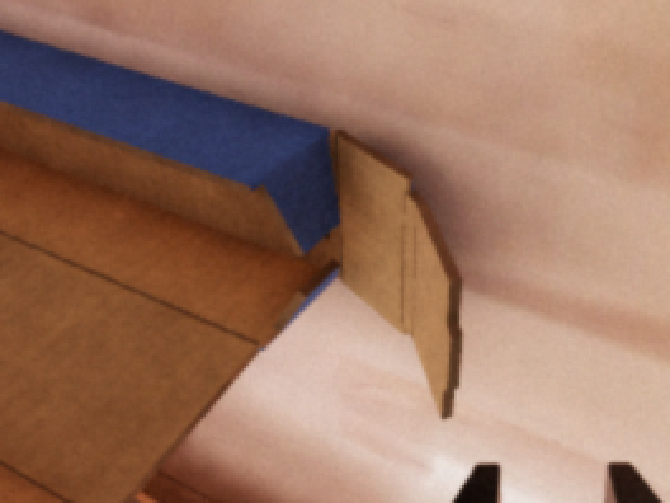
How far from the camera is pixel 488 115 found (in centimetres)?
12.6

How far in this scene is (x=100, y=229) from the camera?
0.671ft

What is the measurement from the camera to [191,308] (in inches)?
6.90

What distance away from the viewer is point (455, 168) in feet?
0.46

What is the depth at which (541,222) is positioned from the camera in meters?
0.13

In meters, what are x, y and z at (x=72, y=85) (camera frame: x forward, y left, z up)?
(0.179, 0.064, 0.046)

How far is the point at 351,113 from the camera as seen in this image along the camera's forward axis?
149 millimetres

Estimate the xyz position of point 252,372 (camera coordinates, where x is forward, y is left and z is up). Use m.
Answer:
(0.246, 0.022, -0.038)

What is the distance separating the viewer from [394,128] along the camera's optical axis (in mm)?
144

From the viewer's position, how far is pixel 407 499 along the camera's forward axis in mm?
235

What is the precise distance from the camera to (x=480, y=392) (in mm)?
180
